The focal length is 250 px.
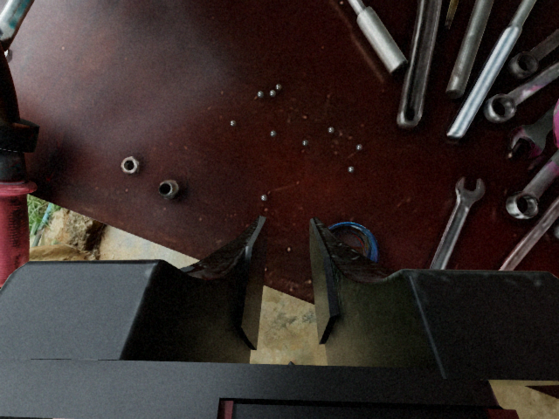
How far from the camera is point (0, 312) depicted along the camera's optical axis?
0.030 metres

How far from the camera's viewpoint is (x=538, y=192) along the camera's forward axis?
7.02 inches

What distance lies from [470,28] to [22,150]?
1.072 ft

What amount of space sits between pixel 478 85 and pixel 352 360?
0.681 feet

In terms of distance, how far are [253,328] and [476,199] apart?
17.9 centimetres

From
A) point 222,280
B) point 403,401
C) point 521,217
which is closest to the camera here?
point 403,401

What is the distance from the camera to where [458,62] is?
0.594 feet

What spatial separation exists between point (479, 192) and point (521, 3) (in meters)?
0.143

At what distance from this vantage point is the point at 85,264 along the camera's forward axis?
3.4 cm

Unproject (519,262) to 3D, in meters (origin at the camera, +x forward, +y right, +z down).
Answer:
(0.177, 0.169, 0.037)

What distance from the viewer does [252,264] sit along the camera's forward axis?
9.6 centimetres

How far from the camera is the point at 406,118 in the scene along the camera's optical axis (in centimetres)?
17.7

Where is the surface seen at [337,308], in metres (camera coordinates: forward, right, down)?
(0.079, 0.018, 0.031)

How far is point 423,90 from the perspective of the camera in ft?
0.585

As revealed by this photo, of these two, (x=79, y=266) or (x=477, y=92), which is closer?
(x=79, y=266)

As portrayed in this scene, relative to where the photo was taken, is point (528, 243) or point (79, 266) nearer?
point (79, 266)

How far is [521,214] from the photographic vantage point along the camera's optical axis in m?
0.176

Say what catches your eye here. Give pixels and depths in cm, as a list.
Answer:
- open end wrench (468, 196): 18.0 cm
- chrome ratchet handle (468, 114): 17.5 cm
- socket wrench (383, 46): 17.7 cm
- long combination wrench (553, 72): 18.2 cm
- hex nut (122, 168): 19.1 cm
- grey metal rod (479, 15): 18.0 cm
